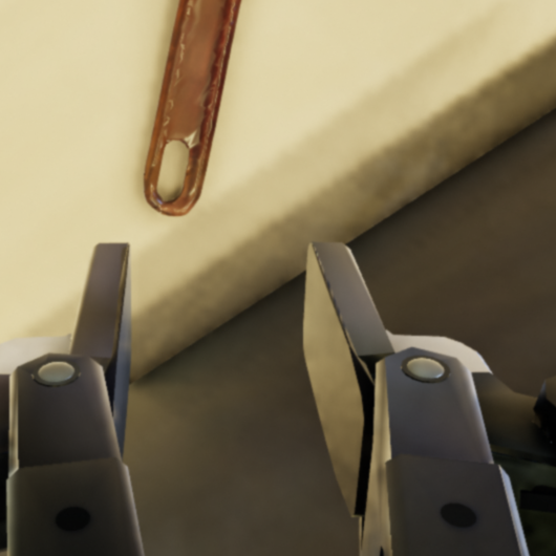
The gap between the jaw tips and the spot at x=537, y=276 is about 124 mm.
The gap between the jaw tips and the spot at x=190, y=539 is about 120 mm.
The gap between the jaw tips and the spot at x=176, y=350 is about 190 mm.
